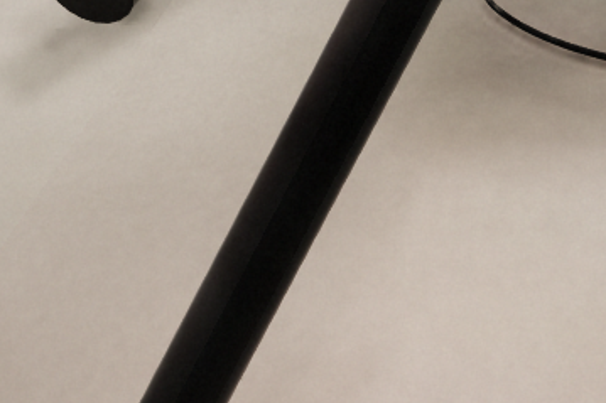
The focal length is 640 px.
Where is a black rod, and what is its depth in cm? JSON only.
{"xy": [260, 258], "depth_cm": 10.1}
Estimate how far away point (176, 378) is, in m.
0.103
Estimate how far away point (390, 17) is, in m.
0.099
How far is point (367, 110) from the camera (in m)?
0.101
